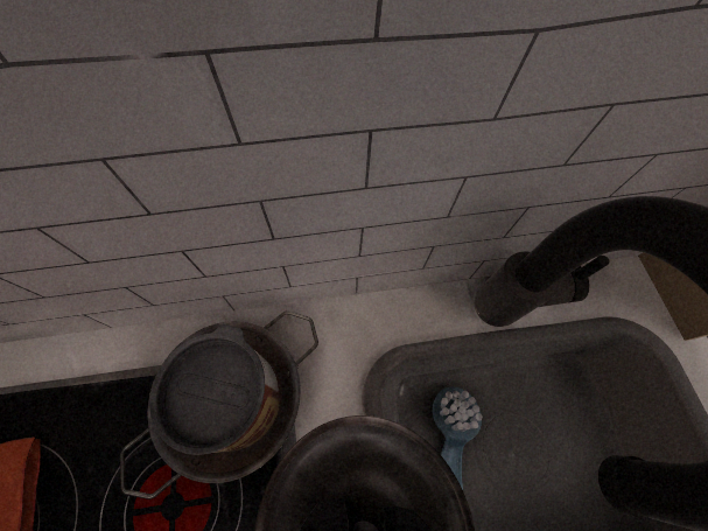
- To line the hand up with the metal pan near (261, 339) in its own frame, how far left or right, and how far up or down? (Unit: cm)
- 7 centimeters left / 6 centimeters up.
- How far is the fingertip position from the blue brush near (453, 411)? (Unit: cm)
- 18 centimeters.
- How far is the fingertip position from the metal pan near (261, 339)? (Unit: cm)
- 14 centimeters.
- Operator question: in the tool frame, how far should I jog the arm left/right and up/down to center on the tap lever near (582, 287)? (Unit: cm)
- 16 centimeters right / 9 centimeters up.
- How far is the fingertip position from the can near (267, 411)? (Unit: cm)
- 10 centimeters.
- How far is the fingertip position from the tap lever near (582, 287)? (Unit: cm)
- 21 centimeters.
